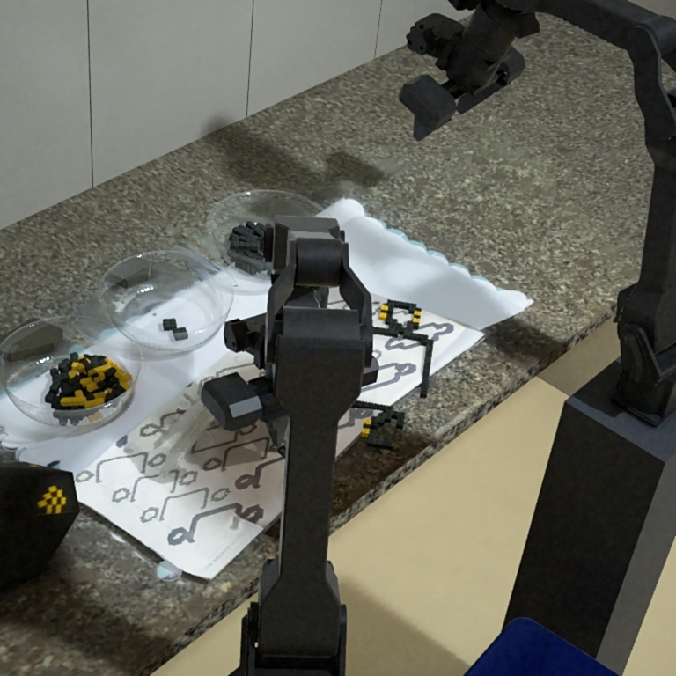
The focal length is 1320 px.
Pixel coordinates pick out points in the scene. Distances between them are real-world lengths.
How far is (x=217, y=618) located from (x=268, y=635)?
7.43 inches

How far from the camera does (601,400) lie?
1.572 meters

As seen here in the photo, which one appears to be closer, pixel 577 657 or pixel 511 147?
pixel 577 657

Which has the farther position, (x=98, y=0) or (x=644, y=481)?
(x=98, y=0)

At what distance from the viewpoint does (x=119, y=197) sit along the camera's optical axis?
1801 millimetres

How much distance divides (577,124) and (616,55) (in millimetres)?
273

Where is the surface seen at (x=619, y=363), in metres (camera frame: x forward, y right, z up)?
(1.630, 0.348, -0.031)

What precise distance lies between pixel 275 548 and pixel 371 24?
42.21 inches

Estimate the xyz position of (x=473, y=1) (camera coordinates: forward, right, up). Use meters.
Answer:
(1.535, 0.157, 0.392)

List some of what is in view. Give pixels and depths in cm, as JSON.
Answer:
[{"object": "clear bowl", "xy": [150, 297], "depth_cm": 163.4}]

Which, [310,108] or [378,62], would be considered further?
[378,62]

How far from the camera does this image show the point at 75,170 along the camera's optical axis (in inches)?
69.73

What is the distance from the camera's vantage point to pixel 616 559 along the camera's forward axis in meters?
1.621

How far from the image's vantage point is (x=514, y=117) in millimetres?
2076

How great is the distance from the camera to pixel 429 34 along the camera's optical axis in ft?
5.144

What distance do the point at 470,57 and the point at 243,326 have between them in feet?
1.453

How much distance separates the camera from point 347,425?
4.866 feet

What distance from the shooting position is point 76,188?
70.47 inches
